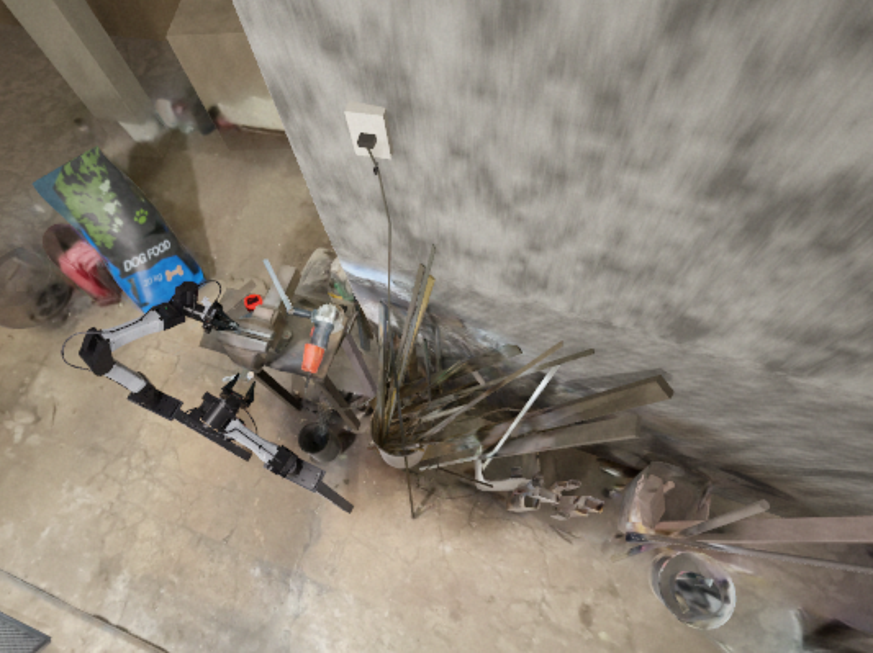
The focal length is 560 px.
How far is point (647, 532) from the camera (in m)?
2.126
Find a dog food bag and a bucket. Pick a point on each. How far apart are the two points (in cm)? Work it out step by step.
Dog food bag: at (161, 256), depth ≈ 313.7 cm
Bucket: at (655, 575), depth ≈ 232.6 cm
Gap across the image ≈ 282.1 cm
Depth gap = 313.7 - 232.6 = 81.1 cm
Total distance = sqrt(gap across the image^2 + depth gap^2) = sqrt(282.1^2 + 81.1^2) = 293.5 cm
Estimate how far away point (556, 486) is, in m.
2.315
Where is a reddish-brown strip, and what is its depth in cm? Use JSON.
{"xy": [826, 532], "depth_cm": 170.3}
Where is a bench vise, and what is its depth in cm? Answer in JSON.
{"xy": [272, 319], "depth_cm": 206.1}
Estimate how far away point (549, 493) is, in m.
2.355
